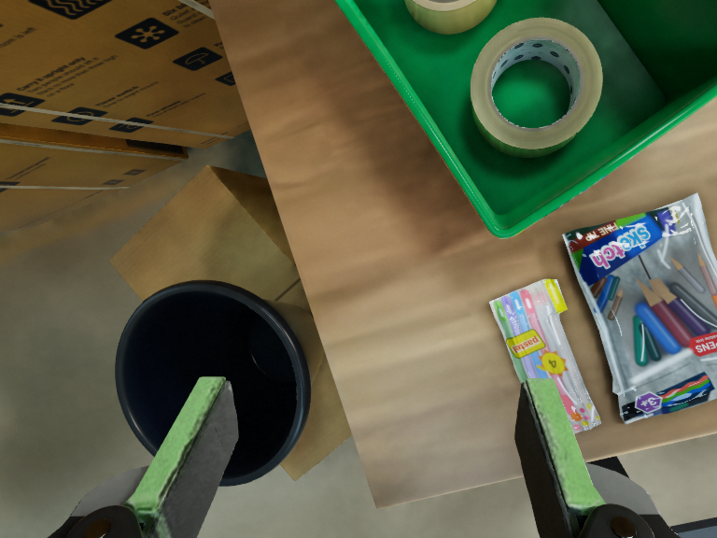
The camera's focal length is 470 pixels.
In the comparison between pixel (110, 448) and pixel (357, 181), the closer to the camera is pixel (357, 181).
Between the large pen pack @ (676, 280) and the small pastel pen pack @ (536, 310), the distance is 12.8 centimetres.
Comparing pixel (225, 11) with the small pastel pen pack @ (536, 310), the object at greater depth is pixel (225, 11).
